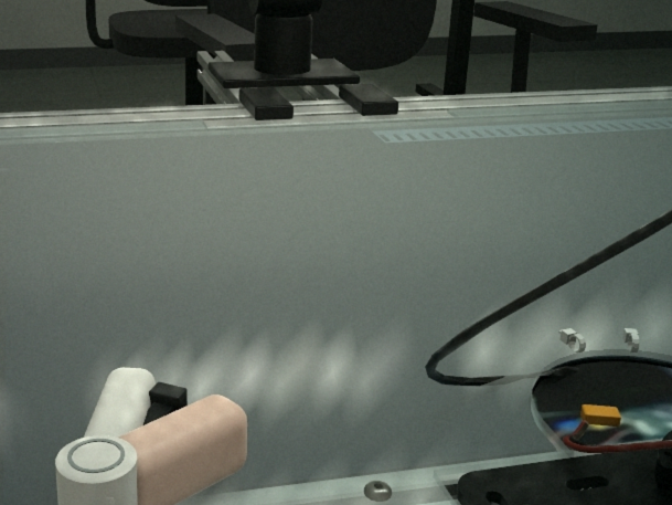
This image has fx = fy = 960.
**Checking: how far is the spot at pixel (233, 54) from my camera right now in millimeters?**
Along the camera's viewing axis, the spot at pixel (233, 54) is 1375 millimeters out.

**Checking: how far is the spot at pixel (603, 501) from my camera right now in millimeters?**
Along the camera's viewing axis, the spot at pixel (603, 501) is 334 millimeters out.

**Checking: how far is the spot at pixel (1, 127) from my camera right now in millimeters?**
Along the camera's viewing axis, the spot at pixel (1, 127) is 726 millimeters out.

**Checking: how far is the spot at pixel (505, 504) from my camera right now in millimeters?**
Along the camera's viewing axis, the spot at pixel (505, 504) is 331 millimeters out.

